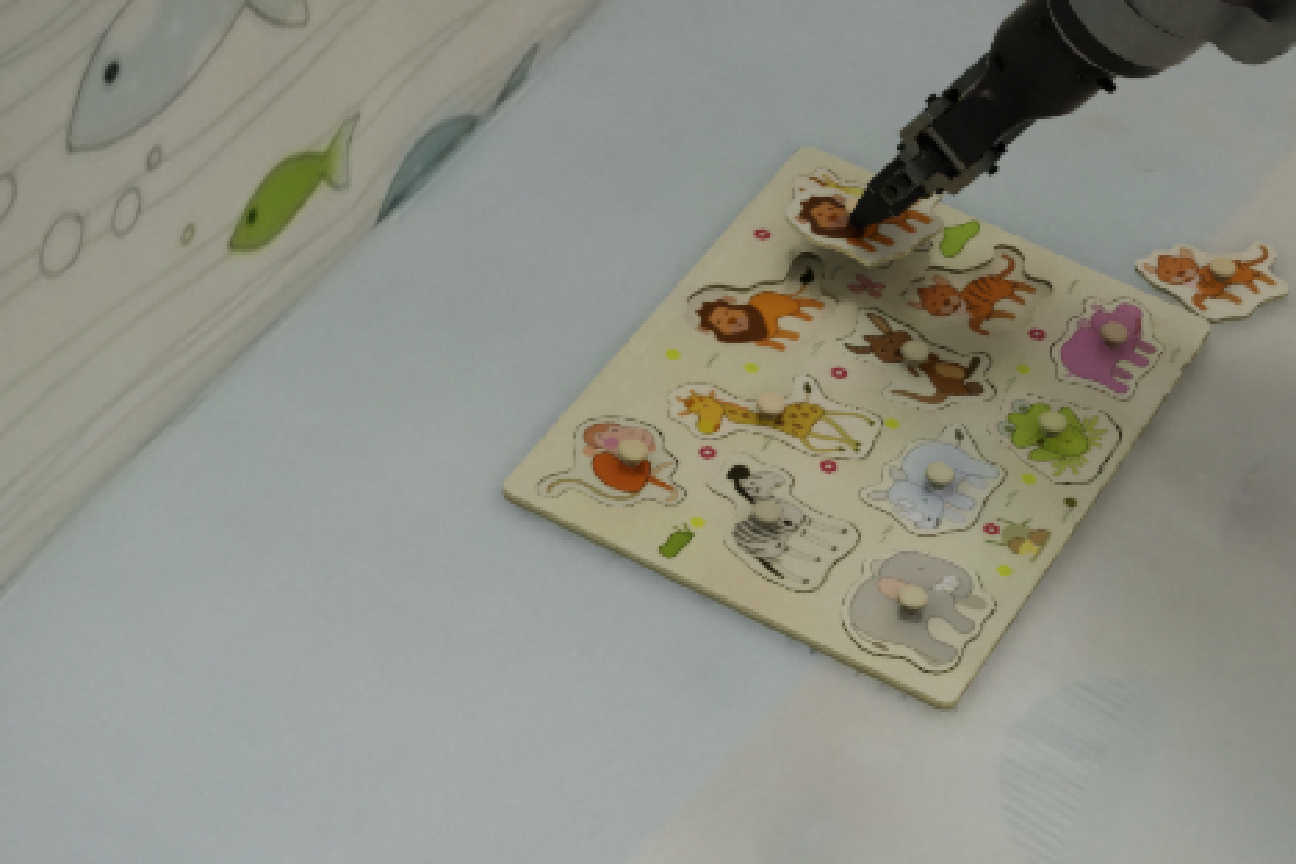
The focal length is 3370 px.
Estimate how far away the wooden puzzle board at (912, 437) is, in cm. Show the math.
Actual span ≈ 21.8 cm
Edges: (653, 312), (1082, 519)
Span in the image = √((1082 − 653)² + (519 − 312)²) = 476 px
Depth = focal length × actual span / span in the image = 3370 × 21.8 / 476 = 154.3 cm
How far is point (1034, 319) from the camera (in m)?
1.556
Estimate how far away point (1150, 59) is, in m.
1.368
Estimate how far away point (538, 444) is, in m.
1.447
